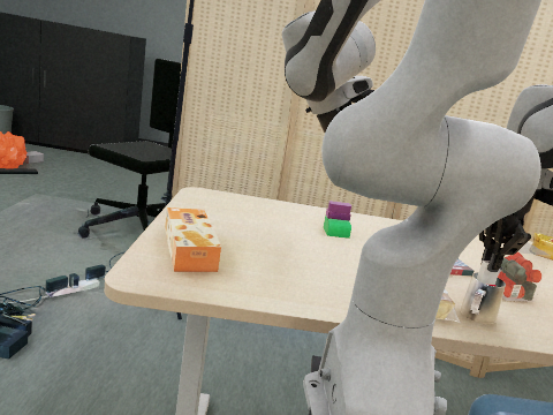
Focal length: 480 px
I'd like to know how much farther the thin black pole at (179,108) is than the green toy block at (332,231) from where the camera is. Report lengths in cm. Reply in plain English.
The additional distance from the camera to the thin black pole at (179,108), beyond the green toy block at (332,231), is 66.8 cm.
How much distance separates the camera from the point at (491,99) in cm? Reply in plain English.
Judging by eye, the point at (491,99) is 177.5 cm from the camera.
Estimate the real-world distance between the thin black pole at (179,108) and the green toy block at (332,231). Report lengths in cm. Reply in plain English.
distance from the thin black pole at (179,108) to the green toy block at (332,231) is roughly 96.3 cm
Quick one: the point at (548,340) nearer the lens than the point at (444,14)?
no
Next: the point at (391,255) or the point at (447,9), which is closer to the camera? Reply in plain English.
The point at (391,255) and the point at (447,9) differ in depth, and the closer of them is the point at (447,9).
depth from camera for the point at (366,314)
Report lengths in cm. Reply in plain English.
From where the picture was taken, the point at (366,314) is about 58.2 cm away.
